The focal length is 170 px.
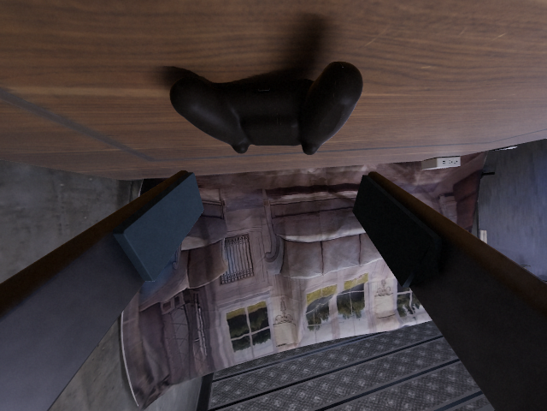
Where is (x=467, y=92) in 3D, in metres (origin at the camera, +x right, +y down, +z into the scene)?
(0.259, -0.152, 0.226)

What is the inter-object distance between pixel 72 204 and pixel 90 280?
645 mm

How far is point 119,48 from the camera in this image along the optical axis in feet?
0.396

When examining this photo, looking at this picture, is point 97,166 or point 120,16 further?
point 97,166

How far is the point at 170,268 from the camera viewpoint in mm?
656

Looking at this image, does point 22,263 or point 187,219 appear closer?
point 187,219

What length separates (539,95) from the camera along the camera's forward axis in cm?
25.5

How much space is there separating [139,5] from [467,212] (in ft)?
4.596

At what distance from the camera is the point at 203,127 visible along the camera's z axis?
0.555 ft

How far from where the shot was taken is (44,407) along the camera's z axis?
1.23 inches

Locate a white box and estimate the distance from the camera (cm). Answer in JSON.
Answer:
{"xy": [440, 163], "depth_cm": 77.7}

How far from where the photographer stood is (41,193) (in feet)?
1.253

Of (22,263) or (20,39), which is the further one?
(22,263)

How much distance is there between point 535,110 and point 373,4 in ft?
1.572

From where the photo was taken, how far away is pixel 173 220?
64mm

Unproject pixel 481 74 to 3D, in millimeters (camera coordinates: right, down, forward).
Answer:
(236, -148, 191)

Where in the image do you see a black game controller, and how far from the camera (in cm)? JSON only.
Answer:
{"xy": [302, 117], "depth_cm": 16.2}

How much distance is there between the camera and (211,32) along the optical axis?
116 mm

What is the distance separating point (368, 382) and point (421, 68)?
6.239 feet
